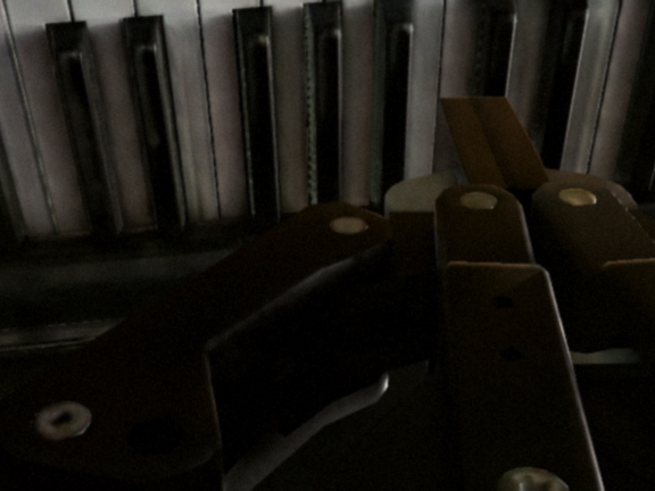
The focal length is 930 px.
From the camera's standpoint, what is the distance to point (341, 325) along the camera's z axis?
0.125 m

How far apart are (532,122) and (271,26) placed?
0.120 meters

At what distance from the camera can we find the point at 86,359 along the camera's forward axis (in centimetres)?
9.7

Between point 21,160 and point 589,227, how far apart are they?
1.001 feet

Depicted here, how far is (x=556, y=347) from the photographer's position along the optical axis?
0.092 meters

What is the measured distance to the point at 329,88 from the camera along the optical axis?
1.193 feet

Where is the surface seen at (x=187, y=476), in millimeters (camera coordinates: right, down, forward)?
(-13, 21, 84)

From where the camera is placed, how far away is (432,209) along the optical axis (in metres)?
0.136

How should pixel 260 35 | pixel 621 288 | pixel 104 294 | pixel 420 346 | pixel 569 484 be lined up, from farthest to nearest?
pixel 104 294, pixel 260 35, pixel 420 346, pixel 621 288, pixel 569 484

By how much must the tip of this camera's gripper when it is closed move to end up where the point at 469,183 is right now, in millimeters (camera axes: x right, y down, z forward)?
(-5, 8, -35)

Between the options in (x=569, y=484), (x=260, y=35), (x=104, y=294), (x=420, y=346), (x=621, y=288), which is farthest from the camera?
(x=104, y=294)

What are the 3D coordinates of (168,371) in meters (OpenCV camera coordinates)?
(-0.016, 0.013, 0.096)

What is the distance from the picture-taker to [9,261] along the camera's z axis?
0.387 m

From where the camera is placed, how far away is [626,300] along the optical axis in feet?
0.332

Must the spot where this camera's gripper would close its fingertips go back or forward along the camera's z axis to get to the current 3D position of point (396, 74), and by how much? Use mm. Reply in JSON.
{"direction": "forward", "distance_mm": 192}

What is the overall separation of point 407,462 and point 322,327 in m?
0.042

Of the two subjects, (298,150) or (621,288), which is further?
(298,150)

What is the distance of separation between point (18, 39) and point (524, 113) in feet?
0.682

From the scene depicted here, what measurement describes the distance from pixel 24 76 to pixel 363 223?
10.70 inches

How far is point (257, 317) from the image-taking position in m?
0.105

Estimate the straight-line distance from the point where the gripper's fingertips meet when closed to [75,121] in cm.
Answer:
22.5

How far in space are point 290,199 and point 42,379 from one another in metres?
0.316

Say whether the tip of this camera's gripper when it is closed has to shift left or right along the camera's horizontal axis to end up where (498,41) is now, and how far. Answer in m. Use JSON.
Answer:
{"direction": "right", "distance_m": 0.041}

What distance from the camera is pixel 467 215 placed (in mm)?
123

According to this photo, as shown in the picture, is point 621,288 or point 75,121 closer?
point 621,288

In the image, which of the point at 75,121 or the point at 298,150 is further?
the point at 298,150

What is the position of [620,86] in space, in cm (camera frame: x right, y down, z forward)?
(12.3, -6.7, 39.6)
